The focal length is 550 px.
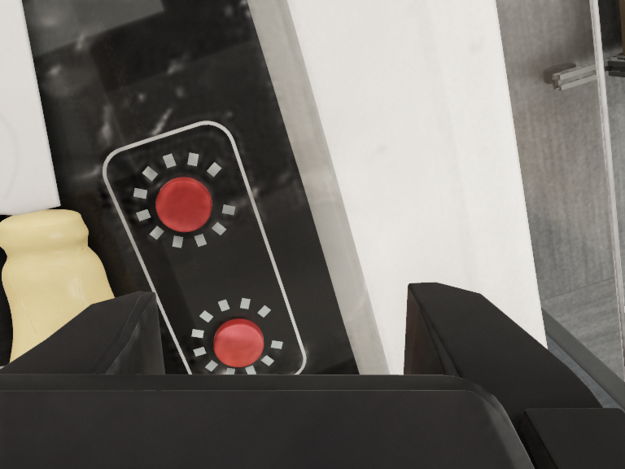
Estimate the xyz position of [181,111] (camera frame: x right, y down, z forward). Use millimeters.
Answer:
(-27, -26, 115)

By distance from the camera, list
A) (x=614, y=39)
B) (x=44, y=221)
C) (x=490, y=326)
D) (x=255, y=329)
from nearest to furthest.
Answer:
1. (x=490, y=326)
2. (x=44, y=221)
3. (x=255, y=329)
4. (x=614, y=39)

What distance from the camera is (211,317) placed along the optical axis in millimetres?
132

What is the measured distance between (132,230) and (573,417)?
9.6cm

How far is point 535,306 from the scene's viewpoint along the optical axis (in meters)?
0.147

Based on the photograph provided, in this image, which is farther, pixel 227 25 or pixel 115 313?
pixel 227 25

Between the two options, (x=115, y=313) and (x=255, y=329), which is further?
(x=255, y=329)

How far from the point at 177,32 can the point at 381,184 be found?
0.182ft

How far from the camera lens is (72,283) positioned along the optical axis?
11.1cm

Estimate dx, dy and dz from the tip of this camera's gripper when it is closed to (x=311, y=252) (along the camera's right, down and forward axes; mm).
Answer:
(4, -17, 33)

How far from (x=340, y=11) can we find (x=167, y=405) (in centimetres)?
10.8

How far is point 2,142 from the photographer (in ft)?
0.348

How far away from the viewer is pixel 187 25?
110 mm

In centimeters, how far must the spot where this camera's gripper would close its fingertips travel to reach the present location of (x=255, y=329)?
3.6

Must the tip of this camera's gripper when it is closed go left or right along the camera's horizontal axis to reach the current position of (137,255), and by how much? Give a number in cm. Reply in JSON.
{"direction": "left", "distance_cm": 3.5}

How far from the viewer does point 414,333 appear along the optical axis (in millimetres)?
91

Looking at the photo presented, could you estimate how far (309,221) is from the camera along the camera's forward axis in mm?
127

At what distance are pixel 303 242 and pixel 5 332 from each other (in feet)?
0.236

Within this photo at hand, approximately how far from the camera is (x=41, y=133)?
10.7 centimetres

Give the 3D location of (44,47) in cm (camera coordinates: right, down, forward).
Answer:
(-5.3, -3.7, 10.8)

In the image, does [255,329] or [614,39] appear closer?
[255,329]

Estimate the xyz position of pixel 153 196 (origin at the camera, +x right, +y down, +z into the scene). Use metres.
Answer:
(-0.035, -0.008, 0.121)

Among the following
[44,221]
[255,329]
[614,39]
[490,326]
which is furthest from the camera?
[614,39]

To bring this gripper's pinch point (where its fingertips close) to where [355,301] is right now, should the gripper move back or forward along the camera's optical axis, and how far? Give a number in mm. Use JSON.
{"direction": "forward", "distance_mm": 38}

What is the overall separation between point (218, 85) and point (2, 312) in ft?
0.233

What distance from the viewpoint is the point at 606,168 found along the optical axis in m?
0.100

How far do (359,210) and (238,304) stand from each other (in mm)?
37
